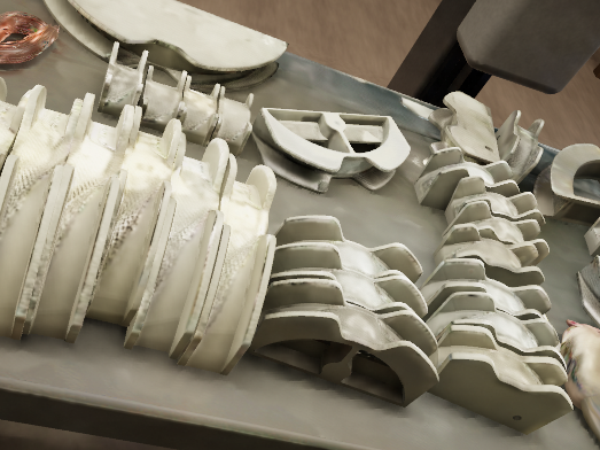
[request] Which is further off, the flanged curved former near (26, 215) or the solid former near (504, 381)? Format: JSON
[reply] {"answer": "solid former"}
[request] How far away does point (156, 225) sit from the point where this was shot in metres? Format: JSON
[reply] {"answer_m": 0.412}
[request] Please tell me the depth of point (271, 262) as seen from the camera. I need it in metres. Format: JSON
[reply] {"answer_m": 0.424}
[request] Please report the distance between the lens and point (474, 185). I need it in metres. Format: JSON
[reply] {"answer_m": 0.639}
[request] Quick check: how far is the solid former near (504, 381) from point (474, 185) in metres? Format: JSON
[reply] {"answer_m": 0.213}
